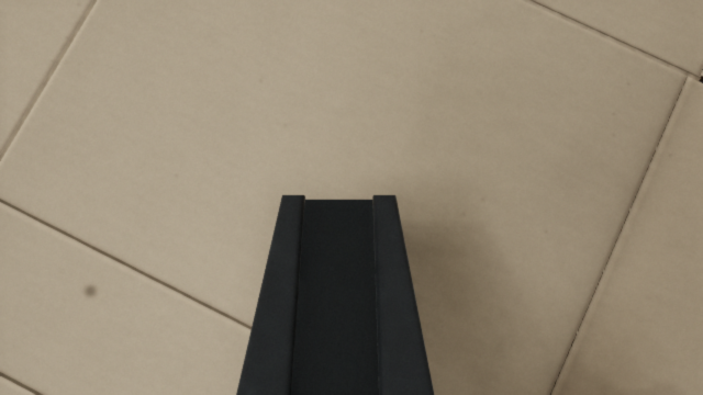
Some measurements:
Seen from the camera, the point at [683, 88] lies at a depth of 20.0 centimeters.
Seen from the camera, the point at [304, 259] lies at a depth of 12.6 centimeters.
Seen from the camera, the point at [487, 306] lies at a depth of 18.9 centimeters.
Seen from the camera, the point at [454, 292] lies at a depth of 19.0 centimeters.
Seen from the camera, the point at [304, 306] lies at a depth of 11.8 centimeters.
